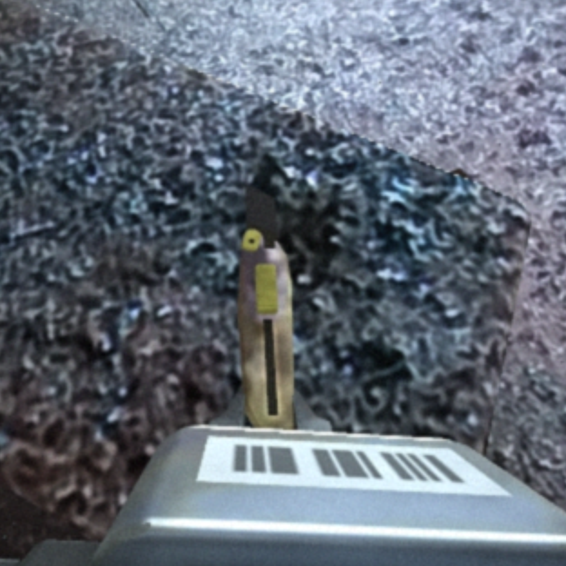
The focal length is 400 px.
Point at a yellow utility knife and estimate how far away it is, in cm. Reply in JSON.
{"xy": [260, 289], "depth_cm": 19.0}
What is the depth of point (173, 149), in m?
0.262
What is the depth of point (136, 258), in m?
0.225
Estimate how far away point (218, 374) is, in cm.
19.5
